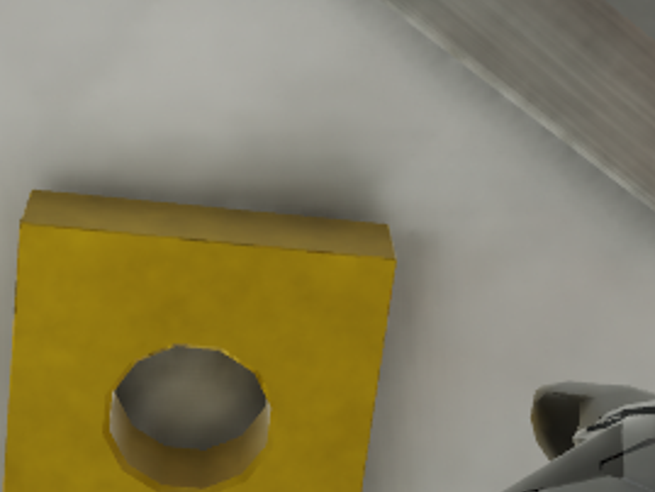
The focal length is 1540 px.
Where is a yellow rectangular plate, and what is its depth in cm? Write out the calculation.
Location: (305, 281)
Edges: (9, 377), (374, 400)
Size in the image = √((374 - 9)² + (400 - 377)²) = 366 px
True size ≈ 5.8 cm
Depth = focal length × true size / size in the image = 1540 × 5.8 / 366 = 24.4 cm
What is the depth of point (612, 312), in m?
0.255
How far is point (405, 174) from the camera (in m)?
0.247
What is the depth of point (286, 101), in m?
0.243
